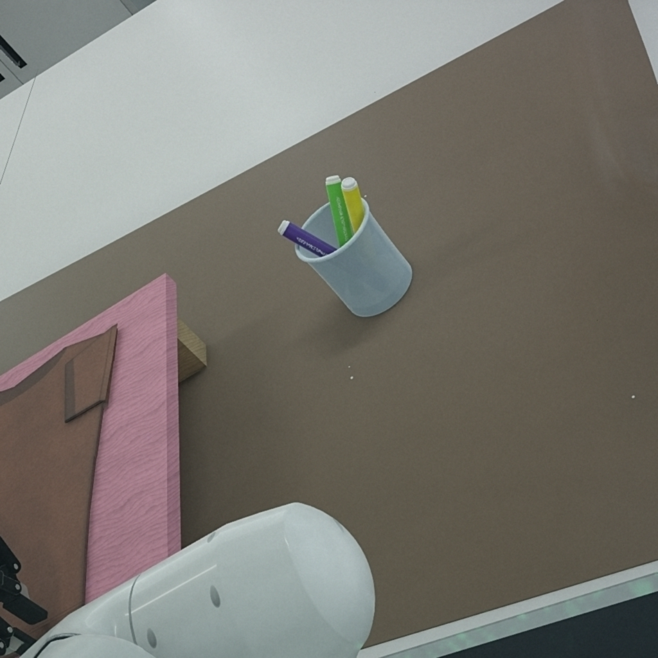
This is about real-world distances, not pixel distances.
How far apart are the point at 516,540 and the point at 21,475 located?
56.0cm

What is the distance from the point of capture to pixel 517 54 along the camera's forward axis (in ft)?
4.576

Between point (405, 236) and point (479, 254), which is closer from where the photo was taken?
point (479, 254)

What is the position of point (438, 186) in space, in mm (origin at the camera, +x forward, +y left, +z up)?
(1314, -127, 165)

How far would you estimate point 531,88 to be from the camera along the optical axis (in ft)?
4.369

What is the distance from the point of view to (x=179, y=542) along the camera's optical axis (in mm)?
1037

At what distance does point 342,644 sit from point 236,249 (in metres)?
0.882

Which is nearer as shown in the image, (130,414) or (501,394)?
(501,394)

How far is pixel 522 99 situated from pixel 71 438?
2.108ft

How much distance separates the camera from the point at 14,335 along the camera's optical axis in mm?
1686

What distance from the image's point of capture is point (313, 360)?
1.241 metres

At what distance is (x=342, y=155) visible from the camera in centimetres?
147.8

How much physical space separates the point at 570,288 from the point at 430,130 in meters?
0.390

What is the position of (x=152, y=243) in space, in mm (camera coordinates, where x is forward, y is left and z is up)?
(1622, 252, 123)

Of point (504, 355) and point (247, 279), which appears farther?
point (247, 279)

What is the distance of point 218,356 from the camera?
4.420ft

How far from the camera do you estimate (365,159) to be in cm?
144.1

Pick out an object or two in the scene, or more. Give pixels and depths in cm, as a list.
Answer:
- purple pen (314, 243): 120.0 cm
- yellow pen (348, 189): 115.5 cm
